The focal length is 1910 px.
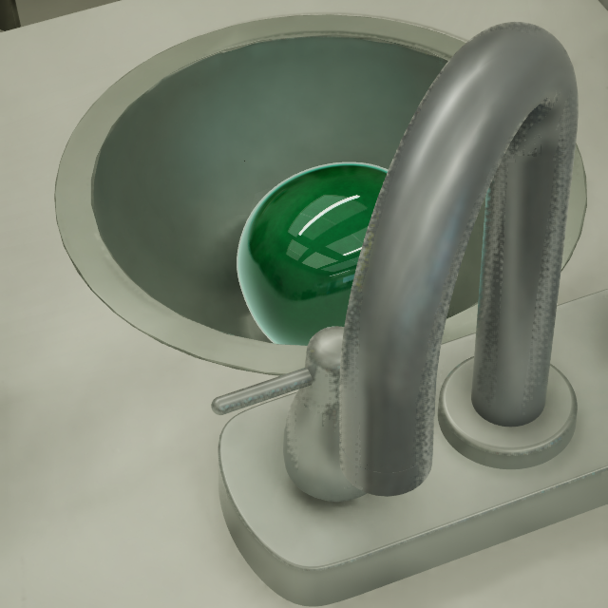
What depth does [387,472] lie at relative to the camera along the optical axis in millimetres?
394

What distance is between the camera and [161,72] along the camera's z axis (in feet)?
2.081

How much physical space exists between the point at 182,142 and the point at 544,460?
20.6 centimetres

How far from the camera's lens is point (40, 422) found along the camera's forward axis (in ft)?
1.742

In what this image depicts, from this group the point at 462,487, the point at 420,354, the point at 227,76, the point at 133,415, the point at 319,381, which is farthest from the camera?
the point at 227,76

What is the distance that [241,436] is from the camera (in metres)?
0.507

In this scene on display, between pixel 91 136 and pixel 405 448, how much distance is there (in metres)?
0.254

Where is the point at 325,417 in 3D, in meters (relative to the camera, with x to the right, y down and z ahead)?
(0.005, 0.028, 0.469)

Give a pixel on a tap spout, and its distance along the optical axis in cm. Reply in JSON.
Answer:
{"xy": [503, 77], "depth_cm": 37.8}

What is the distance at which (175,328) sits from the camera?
1.817ft

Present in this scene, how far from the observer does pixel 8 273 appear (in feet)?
1.876

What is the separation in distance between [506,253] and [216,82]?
0.715ft

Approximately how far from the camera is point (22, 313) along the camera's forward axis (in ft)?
1.838

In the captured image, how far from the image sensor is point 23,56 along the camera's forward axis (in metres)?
0.643

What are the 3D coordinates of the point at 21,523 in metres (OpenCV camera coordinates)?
(-0.075, 0.058, 0.507)

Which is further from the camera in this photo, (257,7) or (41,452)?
(257,7)

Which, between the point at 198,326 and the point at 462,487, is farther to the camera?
the point at 198,326

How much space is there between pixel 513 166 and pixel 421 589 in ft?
0.392
